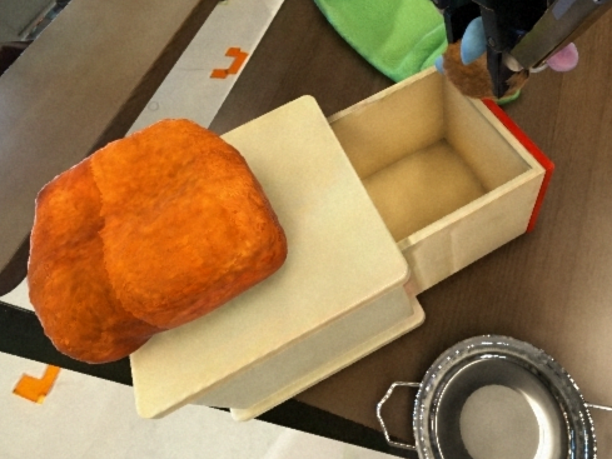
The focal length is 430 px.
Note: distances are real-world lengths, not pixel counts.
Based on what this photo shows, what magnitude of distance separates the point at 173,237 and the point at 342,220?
89mm

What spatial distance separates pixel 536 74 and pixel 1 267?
42.6cm

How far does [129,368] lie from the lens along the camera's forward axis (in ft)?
1.358

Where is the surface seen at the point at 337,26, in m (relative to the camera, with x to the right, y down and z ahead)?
(0.040, -0.228, 0.453)

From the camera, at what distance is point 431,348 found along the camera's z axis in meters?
0.306

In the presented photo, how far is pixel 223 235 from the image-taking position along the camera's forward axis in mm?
197

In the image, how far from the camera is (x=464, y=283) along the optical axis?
31.3 centimetres

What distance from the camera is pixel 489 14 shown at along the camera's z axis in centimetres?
15.3

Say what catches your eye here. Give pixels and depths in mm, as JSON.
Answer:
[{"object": "orange rounded block", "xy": [129, 223], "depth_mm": 215}, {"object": "toy", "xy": [471, 56], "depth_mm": 185}, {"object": "silver pot", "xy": [517, 425], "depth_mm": 268}]

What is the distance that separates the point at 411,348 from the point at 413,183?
0.128 meters

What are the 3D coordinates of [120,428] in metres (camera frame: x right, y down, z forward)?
(-0.395, 0.437, 1.168)

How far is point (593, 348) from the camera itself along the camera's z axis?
26.6 cm

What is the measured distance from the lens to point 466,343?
270mm

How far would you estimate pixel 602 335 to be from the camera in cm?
26.6

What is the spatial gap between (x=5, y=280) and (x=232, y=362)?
0.156 metres

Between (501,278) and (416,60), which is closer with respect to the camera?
(501,278)
